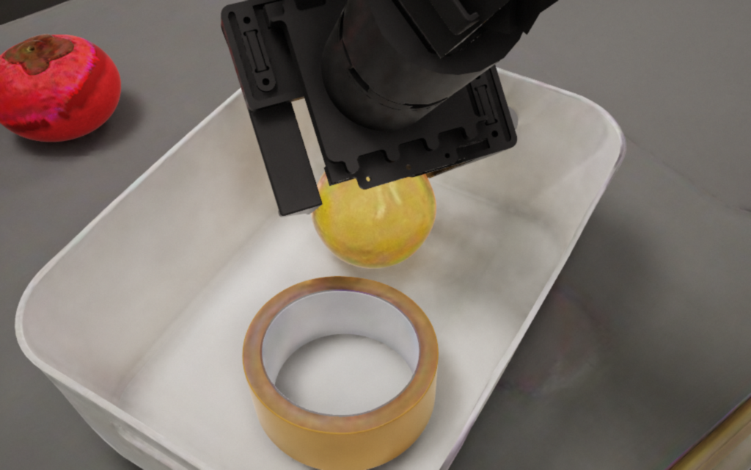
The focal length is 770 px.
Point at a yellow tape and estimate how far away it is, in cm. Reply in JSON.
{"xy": [378, 313], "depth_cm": 41.0}
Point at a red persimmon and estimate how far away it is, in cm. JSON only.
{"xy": [35, 77], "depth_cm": 51.1}
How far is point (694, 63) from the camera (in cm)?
59.8
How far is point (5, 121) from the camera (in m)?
0.525
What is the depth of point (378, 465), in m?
0.379
